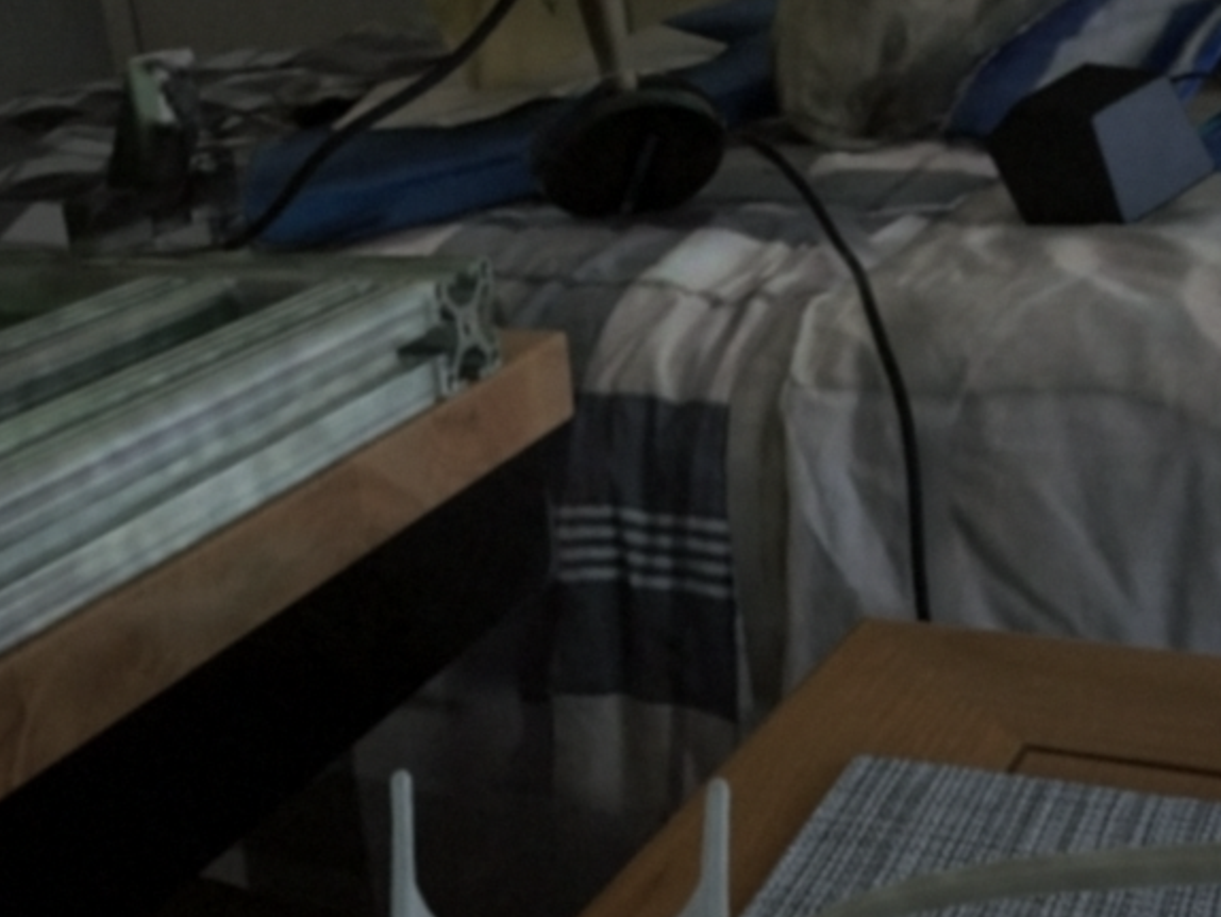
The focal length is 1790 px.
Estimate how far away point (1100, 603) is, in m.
0.80
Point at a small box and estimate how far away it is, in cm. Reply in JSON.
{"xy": [1096, 175], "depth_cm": 98.5}
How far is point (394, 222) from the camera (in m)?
1.10
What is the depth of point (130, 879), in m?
0.47
